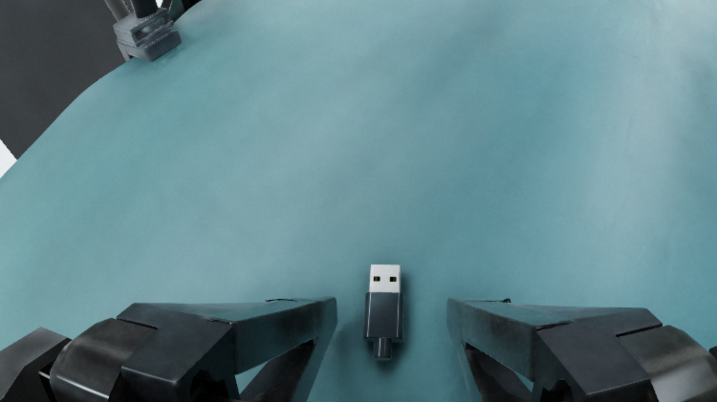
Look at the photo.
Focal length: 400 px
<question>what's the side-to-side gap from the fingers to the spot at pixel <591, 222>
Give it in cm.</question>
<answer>9.1 centimeters right</answer>
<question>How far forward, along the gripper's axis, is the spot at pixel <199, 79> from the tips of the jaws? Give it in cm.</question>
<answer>About 11.9 centimeters</answer>
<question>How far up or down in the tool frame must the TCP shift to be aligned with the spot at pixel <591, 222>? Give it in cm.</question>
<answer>1.8 centimeters up</answer>
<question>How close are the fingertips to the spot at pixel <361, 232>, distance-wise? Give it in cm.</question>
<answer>About 4.3 centimeters</answer>
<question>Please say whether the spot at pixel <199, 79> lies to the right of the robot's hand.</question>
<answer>No</answer>
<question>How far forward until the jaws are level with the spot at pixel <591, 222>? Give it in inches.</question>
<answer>About 1.5 inches</answer>
